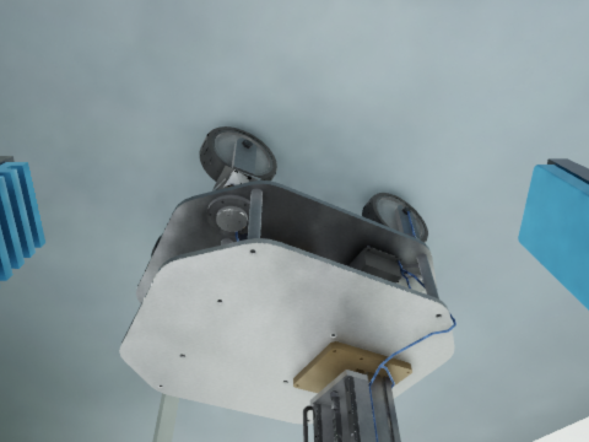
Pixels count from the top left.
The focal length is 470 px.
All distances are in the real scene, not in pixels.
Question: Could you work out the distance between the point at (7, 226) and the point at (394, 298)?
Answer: 780 millimeters

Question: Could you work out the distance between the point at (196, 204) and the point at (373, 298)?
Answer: 352 millimeters

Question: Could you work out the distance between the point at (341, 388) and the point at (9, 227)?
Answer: 908 millimeters

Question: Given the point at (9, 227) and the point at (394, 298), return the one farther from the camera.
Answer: the point at (394, 298)

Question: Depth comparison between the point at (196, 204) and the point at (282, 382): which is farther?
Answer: the point at (282, 382)

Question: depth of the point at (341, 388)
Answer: 916 millimeters

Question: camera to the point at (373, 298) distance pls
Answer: 814 millimeters

